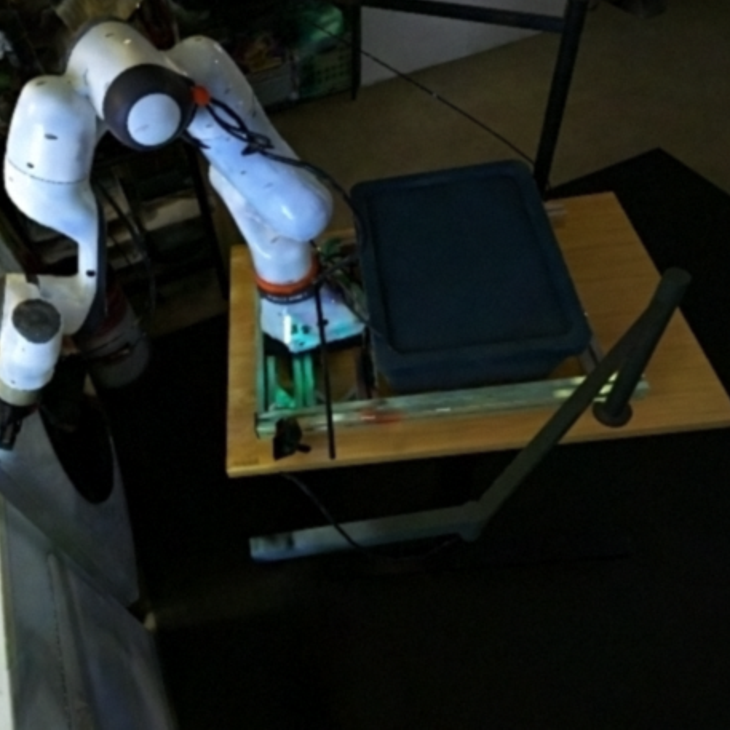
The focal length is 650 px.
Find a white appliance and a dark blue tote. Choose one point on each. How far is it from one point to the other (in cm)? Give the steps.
White appliance: pixel (80, 610), depth ~ 127.5 cm
Dark blue tote: pixel (468, 246), depth ~ 125.6 cm
Difference across the image ~ 104.5 cm
Depth difference = 127.5 - 125.6 = 1.9 cm
Distance = sqrt(difference across the image**2 + depth difference**2) = sqrt(104.5**2 + 1.9**2) = 104.5 cm
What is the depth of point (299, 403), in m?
1.24
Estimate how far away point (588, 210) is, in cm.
148.6
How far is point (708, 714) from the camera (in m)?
1.50
